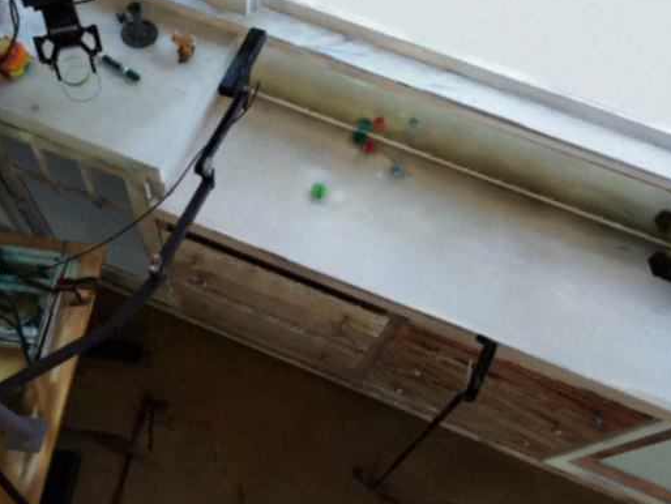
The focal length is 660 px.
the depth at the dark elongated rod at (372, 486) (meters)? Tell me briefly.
Approximately 2.28 meters.
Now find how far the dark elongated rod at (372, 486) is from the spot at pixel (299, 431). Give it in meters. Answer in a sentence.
The distance is about 0.30 meters.
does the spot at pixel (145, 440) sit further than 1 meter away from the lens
Yes
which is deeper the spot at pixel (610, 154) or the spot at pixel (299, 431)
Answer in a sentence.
The spot at pixel (299, 431) is farther.
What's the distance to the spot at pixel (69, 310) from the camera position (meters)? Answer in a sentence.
It's about 1.53 meters away.
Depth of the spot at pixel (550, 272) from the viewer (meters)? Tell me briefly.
Depth: 1.75 meters.
